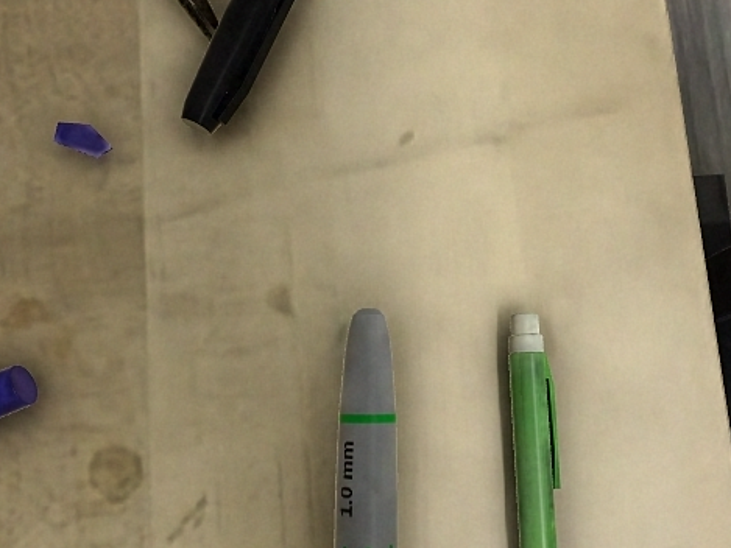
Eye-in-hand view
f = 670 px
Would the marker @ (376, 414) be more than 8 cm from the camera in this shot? yes
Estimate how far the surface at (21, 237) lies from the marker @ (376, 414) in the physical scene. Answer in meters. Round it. 0.10 m
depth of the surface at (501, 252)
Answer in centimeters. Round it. 16 cm
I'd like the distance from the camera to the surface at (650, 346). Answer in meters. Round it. 0.15 m
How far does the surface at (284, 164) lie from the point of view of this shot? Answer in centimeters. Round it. 17 cm
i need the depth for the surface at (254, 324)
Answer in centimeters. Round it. 16 cm
